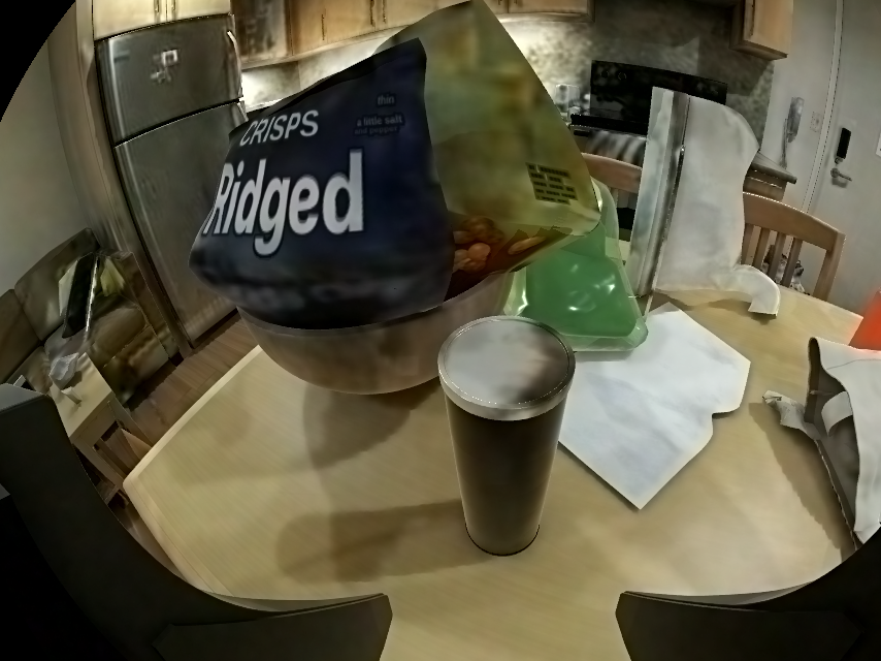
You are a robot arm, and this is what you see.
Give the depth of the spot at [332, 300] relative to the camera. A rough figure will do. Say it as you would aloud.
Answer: twenty-two centimetres
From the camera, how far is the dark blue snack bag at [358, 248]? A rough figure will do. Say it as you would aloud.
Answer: eighteen centimetres
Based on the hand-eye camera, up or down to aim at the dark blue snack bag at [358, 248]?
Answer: up
